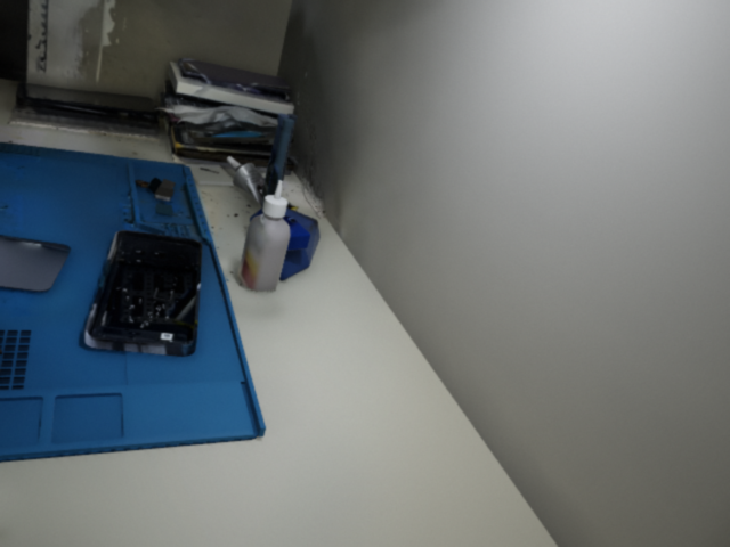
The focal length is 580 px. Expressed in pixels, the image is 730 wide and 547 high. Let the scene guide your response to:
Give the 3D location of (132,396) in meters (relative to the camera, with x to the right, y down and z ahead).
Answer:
(-0.152, 0.080, 0.378)

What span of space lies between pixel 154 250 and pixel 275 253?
11.3cm

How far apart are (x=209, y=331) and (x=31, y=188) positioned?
0.876ft

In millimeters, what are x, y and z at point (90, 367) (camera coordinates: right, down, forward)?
(-187, 64, 393)

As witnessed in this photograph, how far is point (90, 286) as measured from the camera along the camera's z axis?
0.467 m

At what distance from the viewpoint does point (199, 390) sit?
1.307 feet

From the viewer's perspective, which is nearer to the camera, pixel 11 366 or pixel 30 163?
pixel 11 366

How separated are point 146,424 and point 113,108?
515 mm

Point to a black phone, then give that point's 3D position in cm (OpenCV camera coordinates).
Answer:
[86,101], at (-35.1, -21.6, 72.7)

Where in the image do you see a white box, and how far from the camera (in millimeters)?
(204, 89), 748 millimeters

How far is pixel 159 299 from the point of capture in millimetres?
468

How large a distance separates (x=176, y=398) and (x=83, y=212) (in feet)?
0.875

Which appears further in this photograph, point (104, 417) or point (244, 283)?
point (244, 283)

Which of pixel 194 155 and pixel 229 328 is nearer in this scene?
pixel 229 328

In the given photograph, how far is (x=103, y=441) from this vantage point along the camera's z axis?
0.343m

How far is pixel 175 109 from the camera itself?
725mm

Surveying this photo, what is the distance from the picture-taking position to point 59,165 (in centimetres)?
62.5

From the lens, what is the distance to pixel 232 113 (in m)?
0.734

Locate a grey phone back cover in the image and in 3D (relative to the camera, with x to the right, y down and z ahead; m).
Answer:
(24, 254), at (-0.278, -0.015, 0.472)

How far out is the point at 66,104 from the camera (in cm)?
70.8
